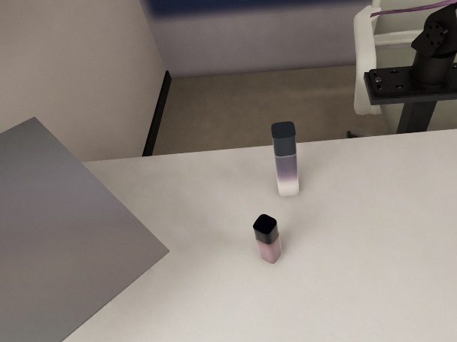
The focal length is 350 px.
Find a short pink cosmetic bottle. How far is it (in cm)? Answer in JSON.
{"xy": [270, 251], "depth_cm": 42.6}
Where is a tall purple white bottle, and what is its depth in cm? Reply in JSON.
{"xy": [288, 166], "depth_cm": 46.4}
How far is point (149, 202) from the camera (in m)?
0.532
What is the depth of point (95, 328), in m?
0.425
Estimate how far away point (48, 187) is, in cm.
42.8
